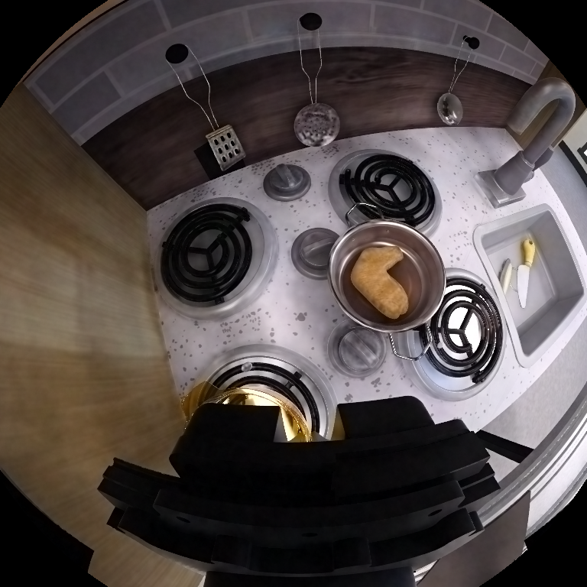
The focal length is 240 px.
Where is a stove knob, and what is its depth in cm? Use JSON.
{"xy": [363, 354], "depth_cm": 18.0}
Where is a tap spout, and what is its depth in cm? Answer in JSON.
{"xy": [524, 153], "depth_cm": 15.8}
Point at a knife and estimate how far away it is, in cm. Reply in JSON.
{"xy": [524, 274], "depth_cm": 26.1}
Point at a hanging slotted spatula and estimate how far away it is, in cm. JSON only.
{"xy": [234, 138], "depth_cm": 19.9}
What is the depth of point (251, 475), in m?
0.04
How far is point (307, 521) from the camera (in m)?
0.02
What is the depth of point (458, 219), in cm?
22.5
